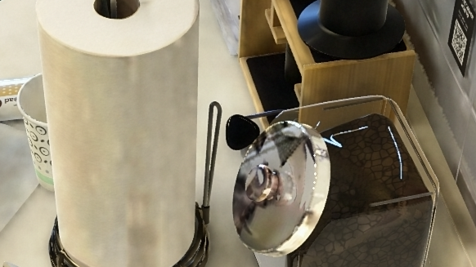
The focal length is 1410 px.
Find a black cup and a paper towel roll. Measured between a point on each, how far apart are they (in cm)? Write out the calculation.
Black cup: at (337, 22), depth ≈ 138.0 cm
Paper towel roll: at (149, 138), depth ≈ 127.5 cm
Gap in the image plane ≈ 21.9 cm
Depth gap = 138.0 - 127.5 = 10.5 cm
Distance = √(gap in the image plane² + depth gap²) = √(21.9² + 10.5²) = 24.3 cm
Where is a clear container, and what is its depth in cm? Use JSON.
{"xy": [373, 198], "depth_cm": 130.2}
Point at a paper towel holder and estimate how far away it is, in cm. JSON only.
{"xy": [203, 212], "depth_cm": 148.7}
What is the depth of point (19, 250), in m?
1.48
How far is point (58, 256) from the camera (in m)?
1.44
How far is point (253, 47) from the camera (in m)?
1.67
